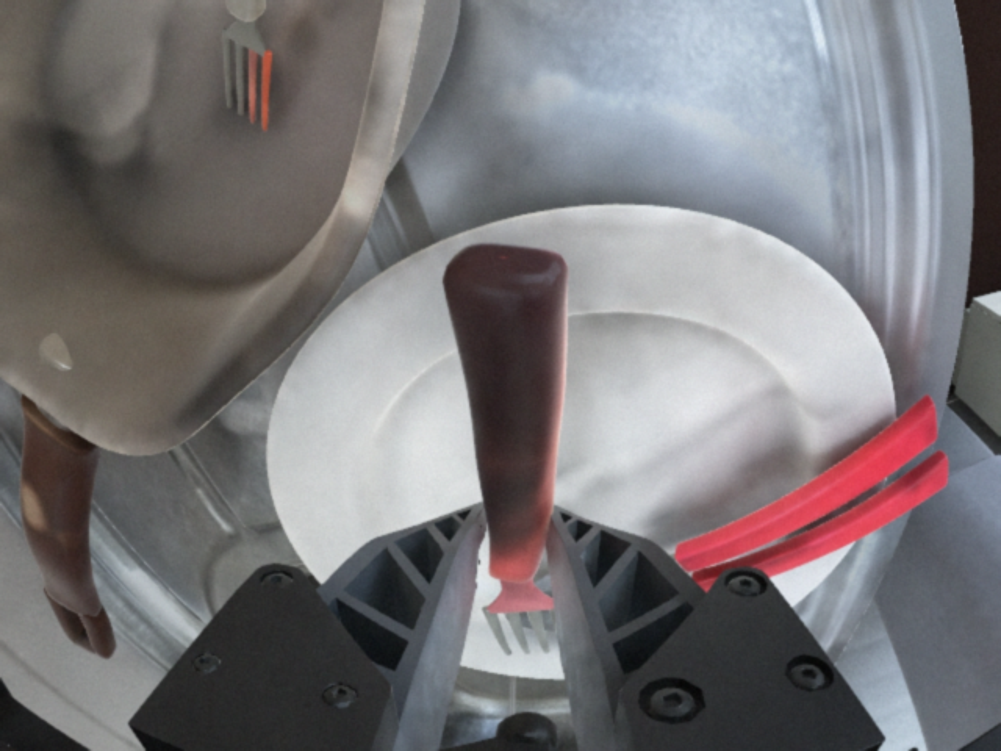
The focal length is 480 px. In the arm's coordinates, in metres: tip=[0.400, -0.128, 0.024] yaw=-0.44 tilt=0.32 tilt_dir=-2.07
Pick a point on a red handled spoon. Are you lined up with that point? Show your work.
Red handled spoon: pixel (787, 557)
Going straight down, the gripper lands at: (521, 402)
Error right in the image ≈ 0.100 m
Error up in the image ≈ -0.047 m
Image right, in the arm's axes = (cos(yaw), sin(yaw)) = (cos(-0.44), sin(-0.44)) = (0.905, -0.426)
Image up, in the arm's axes = (-sin(yaw), cos(yaw)) = (0.426, 0.905)
Move = error right * image right + error up * image up = 0.100 * (0.905, -0.426) + (-0.047) * (0.426, 0.905) = (0.070, -0.085) m
New position = tip + move = (0.400, -0.128) + (0.070, -0.085) = (0.470, -0.213) m
Length of the move = sqrt(0.070^2 + (-0.085)^2) = 0.110 m
Lined up (within 0.02 m)? 0.110 >= 0.02, so no
